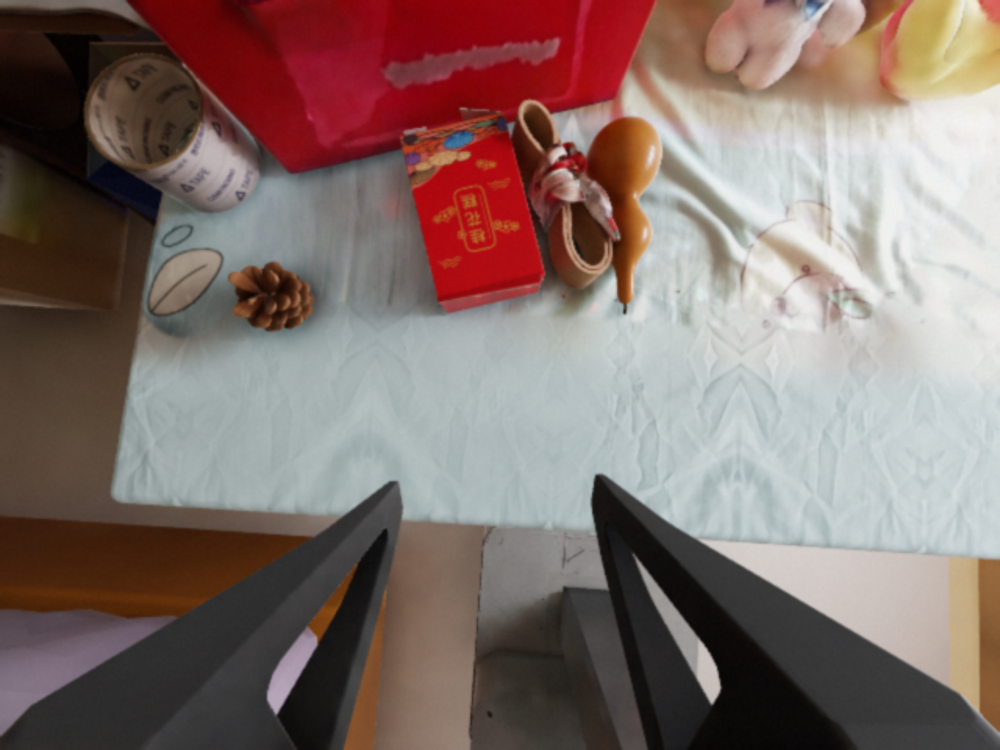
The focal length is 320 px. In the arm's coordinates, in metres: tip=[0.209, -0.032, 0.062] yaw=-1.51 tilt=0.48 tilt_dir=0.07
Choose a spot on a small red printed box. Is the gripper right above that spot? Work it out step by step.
Small red printed box: at (475, 214)
Going straight down, the gripper lands at: (499, 435)
Error right in the picture ≈ -0.016 m
Error up in the picture ≈ 0.155 m
Picture right, in the arm's axes = (cos(yaw), sin(yaw)) = (cos(-1.51), sin(-1.51)) = (0.061, -0.998)
Picture up, in the arm's axes = (-sin(yaw), cos(yaw)) = (0.998, 0.061)
Move = error right × picture right + error up × picture up = -0.016 × (0.061, -0.998) + 0.155 × (0.998, 0.061) = (0.154, 0.025) m
New position = tip + move = (0.209, -0.032) + (0.154, 0.025) = (0.363, -0.007) m
Length of the move = √(0.154² + 0.025²) = 0.156 m
Lined up (within 0.02 m)? 0.156 ≥ 0.02, so no
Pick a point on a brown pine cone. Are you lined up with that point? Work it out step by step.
Brown pine cone: at (275, 297)
Going straight down, the gripper lands at: (499, 435)
Error right in the picture ≈ -0.160 m
Error up in the picture ≈ 0.102 m
Picture right, in the arm's axes = (cos(yaw), sin(yaw)) = (cos(-1.51), sin(-1.51)) = (0.061, -0.998)
Picture up, in the arm's axes = (-sin(yaw), cos(yaw)) = (0.998, 0.061)
Move = error right × picture right + error up × picture up = -0.160 × (0.061, -0.998) + 0.102 × (0.998, 0.061) = (0.092, 0.166) m
New position = tip + move = (0.209, -0.032) + (0.092, 0.166) = (0.301, 0.134) m
Length of the move = √(0.092² + 0.166²) = 0.190 m
Lined up (within 0.02 m)? 0.190 ≥ 0.02, so no
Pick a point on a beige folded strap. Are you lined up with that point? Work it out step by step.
Beige folded strap: at (569, 200)
Going straight down, the gripper lands at: (499, 435)
Error right in the picture ≈ 0.047 m
Error up in the picture ≈ 0.162 m
Picture right, in the arm's axes = (cos(yaw), sin(yaw)) = (cos(-1.51), sin(-1.51)) = (0.061, -0.998)
Picture up, in the arm's axes = (-sin(yaw), cos(yaw)) = (0.998, 0.061)
Move = error right × picture right + error up × picture up = 0.047 × (0.061, -0.998) + 0.162 × (0.998, 0.061) = (0.165, -0.037) m
New position = tip + move = (0.209, -0.032) + (0.165, -0.037) = (0.374, -0.069) m
Length of the move = √(0.165² + (-0.037)²) = 0.169 m
Lined up (within 0.02 m)? 0.169 ≥ 0.02, so no
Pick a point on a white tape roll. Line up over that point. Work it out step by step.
White tape roll: at (203, 171)
Going straight down, the gripper lands at: (499, 435)
Error right in the picture ≈ -0.207 m
Error up in the picture ≈ 0.188 m
Picture right, in the arm's axes = (cos(yaw), sin(yaw)) = (cos(-1.51), sin(-1.51)) = (0.061, -0.998)
Picture up, in the arm's axes = (-sin(yaw), cos(yaw)) = (0.998, 0.061)
Move = error right × picture right + error up × picture up = -0.207 × (0.061, -0.998) + 0.188 × (0.998, 0.061) = (0.175, 0.218) m
New position = tip + move = (0.209, -0.032) + (0.175, 0.218) = (0.384, 0.186) m
Length of the move = √(0.175² + 0.218²) = 0.280 m
Already lined up (within 0.02 m)? 0.280 ≥ 0.02, so no
